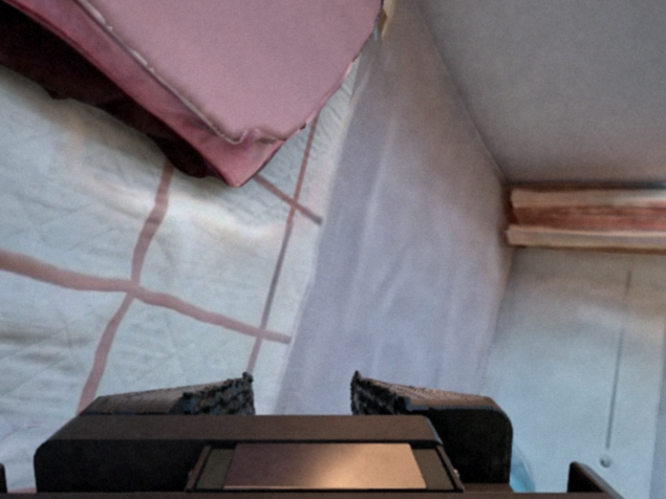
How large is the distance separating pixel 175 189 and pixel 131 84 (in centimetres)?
10.5

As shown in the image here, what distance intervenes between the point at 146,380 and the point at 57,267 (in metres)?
0.13

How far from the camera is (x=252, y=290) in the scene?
435 millimetres

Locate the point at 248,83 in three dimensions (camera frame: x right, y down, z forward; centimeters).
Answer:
(-7.2, -13.9, 32.2)

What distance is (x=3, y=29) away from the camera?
223mm

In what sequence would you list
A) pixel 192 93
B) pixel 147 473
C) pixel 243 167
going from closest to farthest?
1. pixel 147 473
2. pixel 192 93
3. pixel 243 167

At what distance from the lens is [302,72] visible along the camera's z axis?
376 mm

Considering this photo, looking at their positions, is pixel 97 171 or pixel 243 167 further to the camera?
pixel 243 167

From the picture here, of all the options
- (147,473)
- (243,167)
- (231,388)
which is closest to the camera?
(147,473)

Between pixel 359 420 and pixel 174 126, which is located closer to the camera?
pixel 359 420

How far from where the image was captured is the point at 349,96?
560mm

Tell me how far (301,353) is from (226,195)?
242 mm

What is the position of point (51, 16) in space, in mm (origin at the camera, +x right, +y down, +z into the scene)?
(-166, -137, 222)

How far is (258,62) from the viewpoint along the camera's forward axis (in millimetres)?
329

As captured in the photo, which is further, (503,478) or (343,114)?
(343,114)

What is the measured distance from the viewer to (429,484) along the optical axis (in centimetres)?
5.5

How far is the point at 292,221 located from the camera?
1.576 ft

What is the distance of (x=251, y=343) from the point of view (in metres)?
0.44

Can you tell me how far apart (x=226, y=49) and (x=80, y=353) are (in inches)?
10.45

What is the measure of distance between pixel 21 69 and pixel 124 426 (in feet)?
0.90

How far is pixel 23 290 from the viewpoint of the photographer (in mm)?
253

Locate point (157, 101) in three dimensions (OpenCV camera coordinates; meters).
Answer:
(-0.127, -0.107, 0.273)

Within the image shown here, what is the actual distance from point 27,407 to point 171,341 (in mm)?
117
